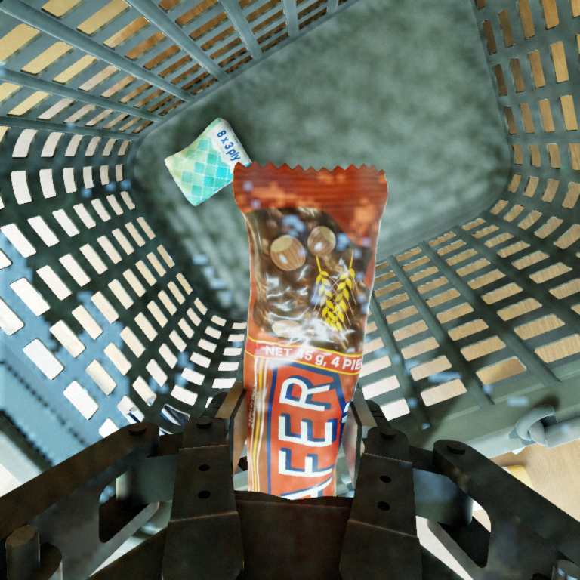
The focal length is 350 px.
The remaining forward travel before the fingers are even with the grey plastic basket near (x=403, y=90) is 8 inches.
To line the gripper up with the grey plastic basket near (x=403, y=90) in its own frame, it must move 9 inches up.
Measured left/right from the fingertips, the grey plastic basket near (x=403, y=90) sits 4 inches right.
